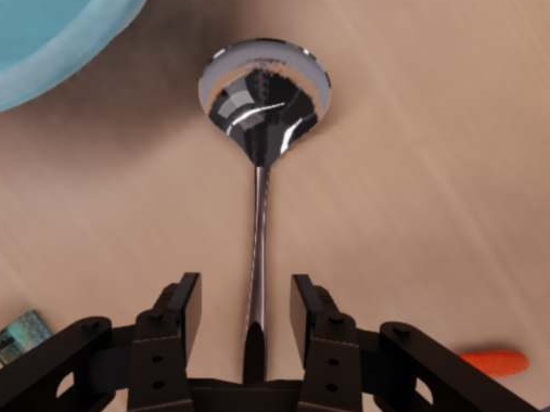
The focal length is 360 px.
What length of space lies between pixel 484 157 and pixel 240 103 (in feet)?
0.511

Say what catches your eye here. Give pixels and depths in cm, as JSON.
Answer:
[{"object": "metal ladle", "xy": [278, 82], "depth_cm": 20.5}]

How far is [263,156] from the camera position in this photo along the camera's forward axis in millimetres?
228

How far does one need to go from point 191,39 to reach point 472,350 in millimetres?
279

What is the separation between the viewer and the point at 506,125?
0.757 ft

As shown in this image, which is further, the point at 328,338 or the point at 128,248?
the point at 128,248

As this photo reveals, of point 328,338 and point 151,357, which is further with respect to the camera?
point 328,338

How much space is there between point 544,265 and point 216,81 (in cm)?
23.9

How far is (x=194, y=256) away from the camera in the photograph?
0.243 metres

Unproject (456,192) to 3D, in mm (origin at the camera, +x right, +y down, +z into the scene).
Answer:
(115, -9, 238)

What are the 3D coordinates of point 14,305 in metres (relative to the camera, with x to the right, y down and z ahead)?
(-0.193, 0.073, 0.247)

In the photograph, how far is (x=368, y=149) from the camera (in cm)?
23.2

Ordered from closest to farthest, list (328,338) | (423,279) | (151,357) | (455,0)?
(151,357) → (328,338) → (455,0) → (423,279)

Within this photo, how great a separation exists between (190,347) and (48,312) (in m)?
0.184

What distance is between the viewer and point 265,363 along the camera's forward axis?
24.7 centimetres

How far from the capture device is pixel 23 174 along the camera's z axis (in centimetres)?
23.1

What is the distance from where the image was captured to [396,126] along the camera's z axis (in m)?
0.230

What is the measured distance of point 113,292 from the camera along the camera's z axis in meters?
0.246
